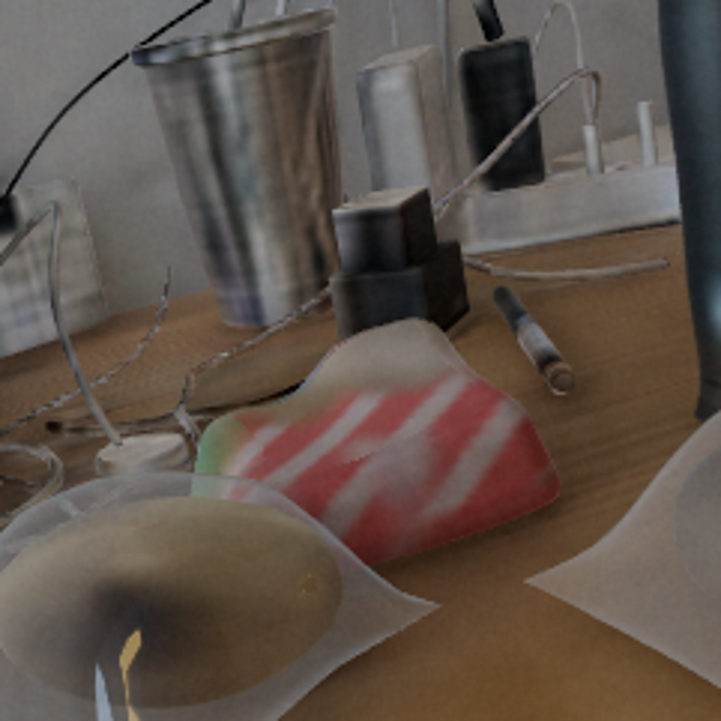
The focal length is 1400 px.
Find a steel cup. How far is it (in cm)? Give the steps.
Location: (261, 228)
Opposite edges: (179, 203), (343, 168)
Size in pixels = sqrt((343 - 179)^2 + (203 - 168)^2) = 168 px
Physical size ≈ 6.9 cm
Distance = focal length * physical size / size in pixels = 1400 * 6.9 / 168 = 57.5 cm
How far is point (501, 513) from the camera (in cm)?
33.8
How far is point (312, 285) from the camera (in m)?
0.584
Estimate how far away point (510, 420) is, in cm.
33.9
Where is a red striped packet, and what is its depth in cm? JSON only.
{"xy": [381, 417], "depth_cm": 35.8}
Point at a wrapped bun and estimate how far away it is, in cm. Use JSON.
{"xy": [142, 599], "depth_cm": 25.7}
